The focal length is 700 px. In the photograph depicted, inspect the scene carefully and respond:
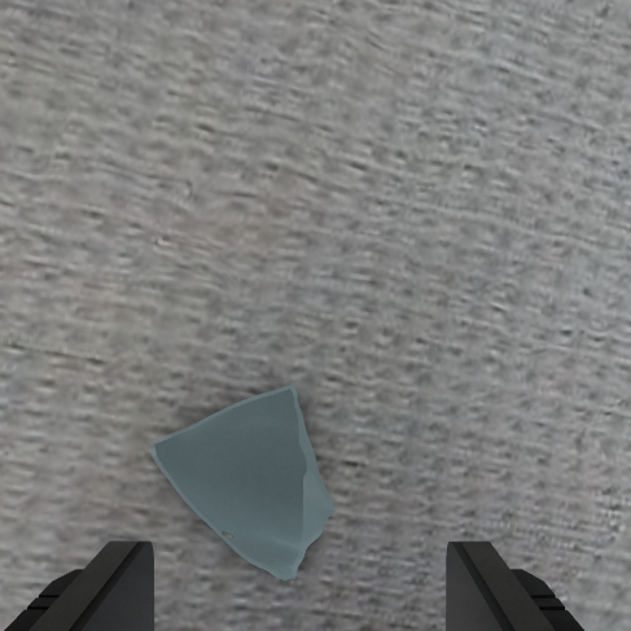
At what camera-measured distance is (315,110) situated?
0.692ft

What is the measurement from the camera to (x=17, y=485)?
197 mm

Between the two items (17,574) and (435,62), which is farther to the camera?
(435,62)

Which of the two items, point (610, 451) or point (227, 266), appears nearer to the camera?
point (227, 266)

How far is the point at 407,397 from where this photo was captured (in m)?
0.217

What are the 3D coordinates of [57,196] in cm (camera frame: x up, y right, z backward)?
(3.4, -7.3, -19.8)

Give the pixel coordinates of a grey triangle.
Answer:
(250,463)

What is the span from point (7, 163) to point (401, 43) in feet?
0.398

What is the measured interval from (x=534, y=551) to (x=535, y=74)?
0.500 ft

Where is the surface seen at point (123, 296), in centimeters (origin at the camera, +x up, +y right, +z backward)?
(0.6, -5.5, -20.2)

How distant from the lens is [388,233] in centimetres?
21.5

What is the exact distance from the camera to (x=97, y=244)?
0.657 ft

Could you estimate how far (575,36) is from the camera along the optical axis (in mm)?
225

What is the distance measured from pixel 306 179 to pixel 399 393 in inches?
2.81

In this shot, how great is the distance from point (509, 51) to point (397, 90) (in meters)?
0.040

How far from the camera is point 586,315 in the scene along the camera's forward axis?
0.227 meters

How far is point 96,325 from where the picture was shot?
0.200 m
